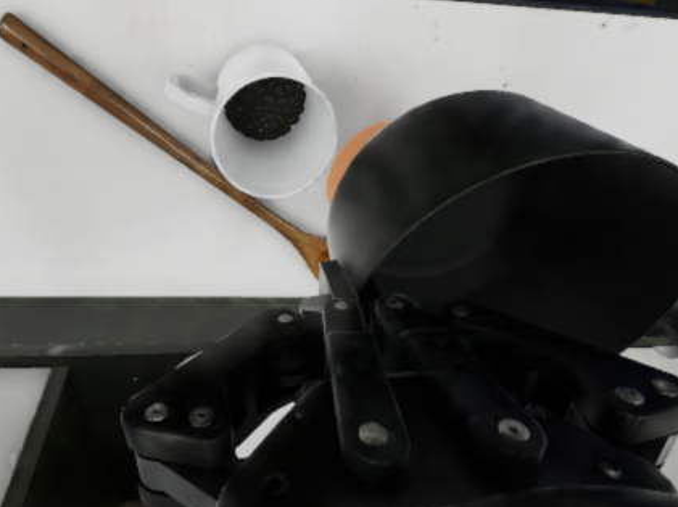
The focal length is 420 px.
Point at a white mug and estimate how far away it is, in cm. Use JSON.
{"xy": [271, 177], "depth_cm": 27.3}
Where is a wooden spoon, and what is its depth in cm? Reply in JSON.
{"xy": [161, 139], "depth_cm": 29.8}
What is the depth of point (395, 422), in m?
0.079
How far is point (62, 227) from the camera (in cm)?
34.9
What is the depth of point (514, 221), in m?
0.231
